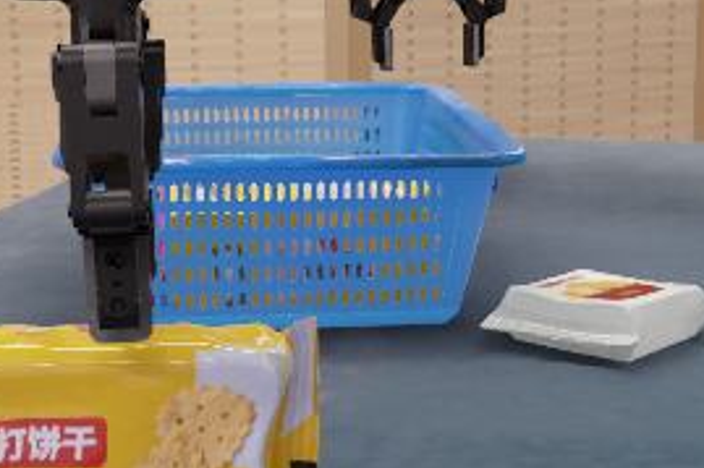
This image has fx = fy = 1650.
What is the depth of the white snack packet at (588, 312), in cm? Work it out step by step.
True span ≈ 11.1 cm
Endpoints: (502, 300), (698, 329)
Span in the image = √((698 − 502)² + (329 − 300)²) = 198 px
Depth = focal length × true span / span in the image = 1650 × 11.1 / 198 = 92.5 cm
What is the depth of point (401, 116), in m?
1.222
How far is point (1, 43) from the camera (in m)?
2.062
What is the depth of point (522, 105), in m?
2.178
